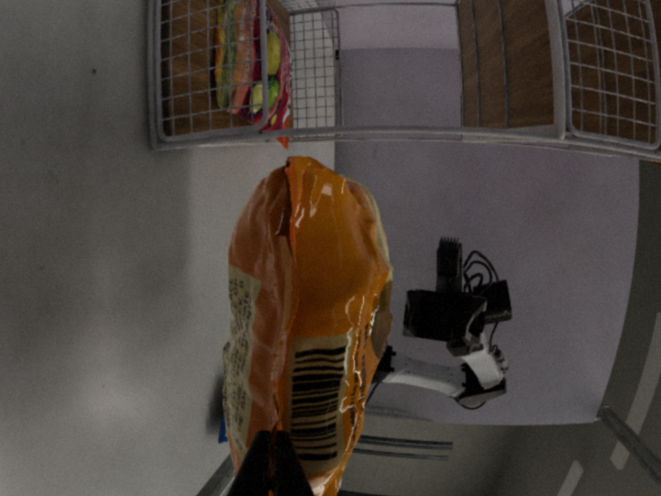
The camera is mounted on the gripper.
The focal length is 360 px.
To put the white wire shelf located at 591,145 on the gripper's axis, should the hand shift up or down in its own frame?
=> up
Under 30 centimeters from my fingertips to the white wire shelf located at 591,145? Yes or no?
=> yes
